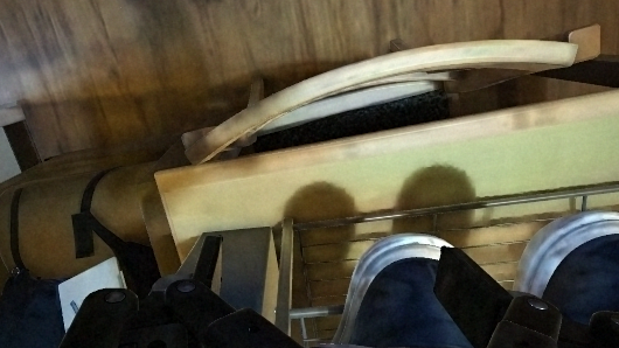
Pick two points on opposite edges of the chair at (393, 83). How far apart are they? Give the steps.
Real size ≈ 37.9 cm
Opposite edges: (239, 112), (600, 45)
Size in pixels = √((600 - 239)² + (112 - 45)²) = 367 px
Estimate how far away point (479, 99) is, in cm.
124.2
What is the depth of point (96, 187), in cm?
102.6
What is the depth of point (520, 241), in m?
0.566
